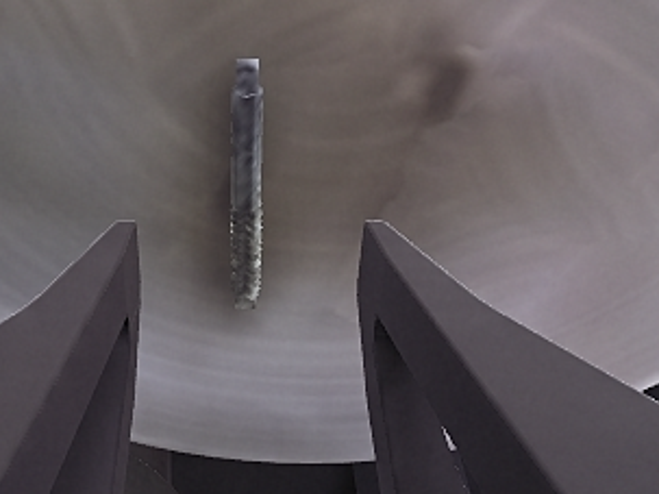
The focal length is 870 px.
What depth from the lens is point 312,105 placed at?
14.8cm

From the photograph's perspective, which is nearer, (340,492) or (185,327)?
(185,327)

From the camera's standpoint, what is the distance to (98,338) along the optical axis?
0.310ft

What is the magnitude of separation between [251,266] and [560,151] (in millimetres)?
59

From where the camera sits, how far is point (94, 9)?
0.133m

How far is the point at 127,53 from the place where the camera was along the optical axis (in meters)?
0.138

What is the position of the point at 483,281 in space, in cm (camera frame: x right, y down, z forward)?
(3.0, 0.7, 17.7)

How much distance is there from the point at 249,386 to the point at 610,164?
0.085 metres

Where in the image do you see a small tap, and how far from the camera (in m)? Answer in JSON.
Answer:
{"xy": [242, 138], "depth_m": 0.144}

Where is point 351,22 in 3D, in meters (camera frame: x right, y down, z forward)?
(0.003, -0.036, 0.140)

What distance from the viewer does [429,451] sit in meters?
0.115

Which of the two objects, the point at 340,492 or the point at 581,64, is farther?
the point at 340,492

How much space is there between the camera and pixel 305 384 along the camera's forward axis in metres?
0.190

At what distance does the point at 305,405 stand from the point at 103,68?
0.295ft

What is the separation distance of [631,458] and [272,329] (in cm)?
11.6

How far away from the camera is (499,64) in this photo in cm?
14.7

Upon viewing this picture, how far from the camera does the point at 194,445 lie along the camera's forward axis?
0.200 metres
